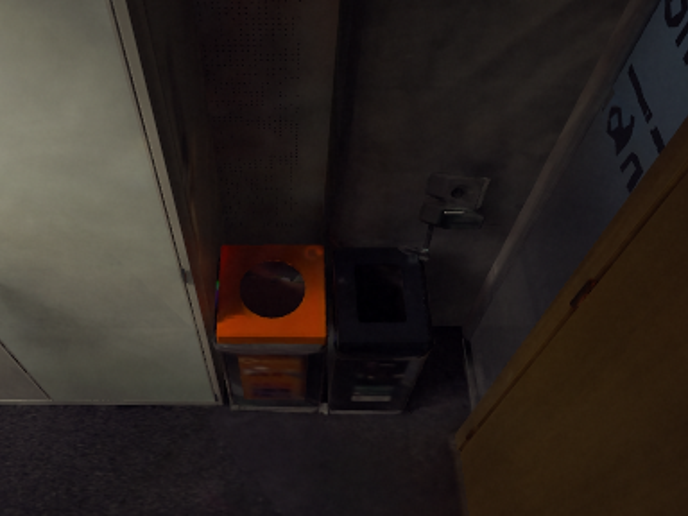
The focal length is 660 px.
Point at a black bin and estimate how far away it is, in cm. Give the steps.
Pixel: (414, 341)
Opposite edges: (335, 299), (424, 299)
Span in the image = 424 - 335 = 89 px
Physical span ≈ 26.6 cm
Depth = focal length × physical span / span in the image = 660 × 26.6 / 89 = 197.3 cm
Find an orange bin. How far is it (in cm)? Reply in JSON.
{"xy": [282, 380], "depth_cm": 223.5}
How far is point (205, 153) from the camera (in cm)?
201.6
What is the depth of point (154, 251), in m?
1.60
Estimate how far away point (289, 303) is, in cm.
239.3
